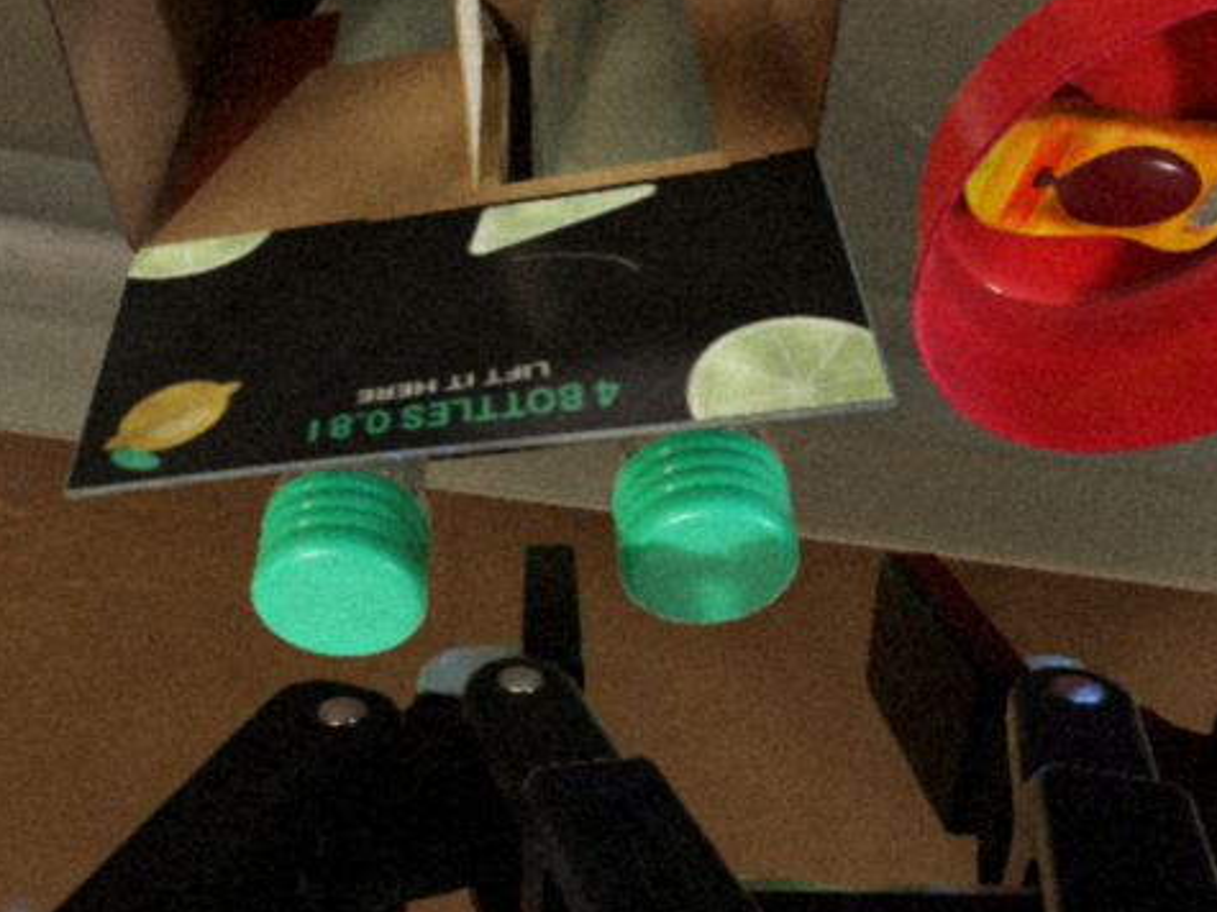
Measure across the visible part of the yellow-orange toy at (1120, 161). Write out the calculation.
Physical size ≈ 3.1 cm
Opposite edges: (1110, 235), (1128, 107)
Apparent size = √((1128 - 1110)² + (235 - 107)²) = 129 px
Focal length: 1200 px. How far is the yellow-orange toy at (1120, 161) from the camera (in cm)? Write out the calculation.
Distance = focal length × physical size / apparent size = 1200 × 3.1 / 129 = 28.8 cm
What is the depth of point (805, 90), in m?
0.183
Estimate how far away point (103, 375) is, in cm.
17.4
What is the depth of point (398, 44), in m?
0.237
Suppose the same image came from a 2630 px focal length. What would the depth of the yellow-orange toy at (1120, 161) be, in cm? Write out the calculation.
Distance = focal length × physical size / apparent size = 2630 × 3.1 / 129 = 63.2 cm
